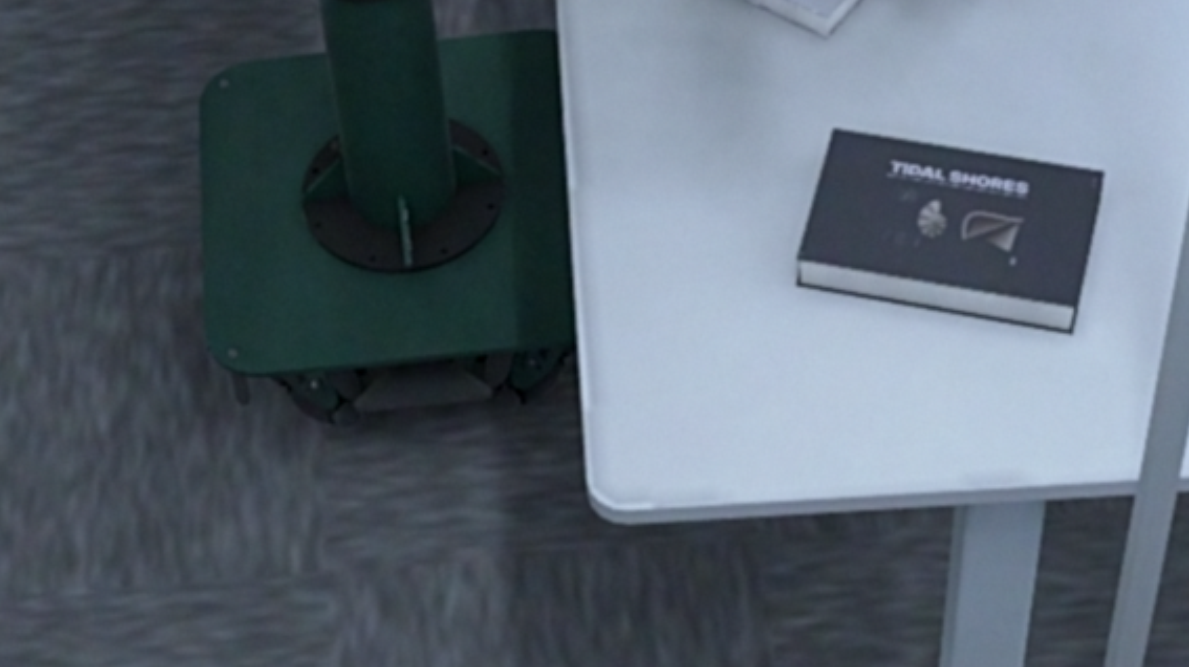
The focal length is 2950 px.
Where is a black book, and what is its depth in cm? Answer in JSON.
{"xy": [1041, 240], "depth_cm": 281.6}
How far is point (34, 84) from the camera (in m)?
4.143
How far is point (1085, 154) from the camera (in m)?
2.929
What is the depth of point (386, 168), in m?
3.471
